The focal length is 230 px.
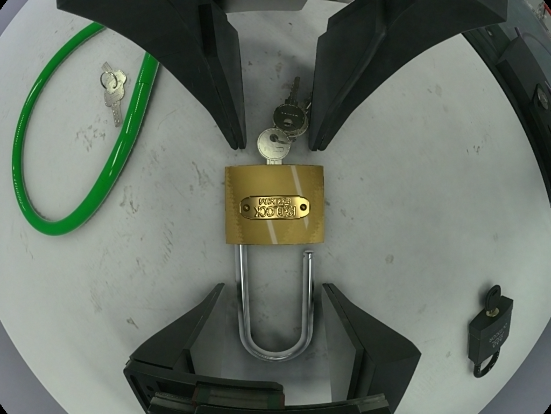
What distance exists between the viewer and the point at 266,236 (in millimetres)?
128

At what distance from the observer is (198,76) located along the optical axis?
0.071 metres

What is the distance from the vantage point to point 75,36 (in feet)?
0.411

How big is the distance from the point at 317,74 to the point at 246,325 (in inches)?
5.99

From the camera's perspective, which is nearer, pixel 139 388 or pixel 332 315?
pixel 139 388

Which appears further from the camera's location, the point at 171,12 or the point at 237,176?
the point at 237,176

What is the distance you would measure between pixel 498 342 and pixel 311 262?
225 mm

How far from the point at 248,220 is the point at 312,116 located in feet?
0.227

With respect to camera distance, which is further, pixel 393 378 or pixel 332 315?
pixel 332 315

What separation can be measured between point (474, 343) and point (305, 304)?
186 mm

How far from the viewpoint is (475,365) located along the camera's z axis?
0.454 feet

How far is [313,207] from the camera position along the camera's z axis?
0.130 m

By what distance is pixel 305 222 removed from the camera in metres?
0.129

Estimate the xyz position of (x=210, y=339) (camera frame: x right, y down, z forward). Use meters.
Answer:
(-0.033, 0.066, 0.100)

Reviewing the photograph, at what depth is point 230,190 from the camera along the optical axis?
130 millimetres

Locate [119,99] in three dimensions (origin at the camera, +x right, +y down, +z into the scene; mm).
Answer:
(-121, -83, 139)

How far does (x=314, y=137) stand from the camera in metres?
0.120
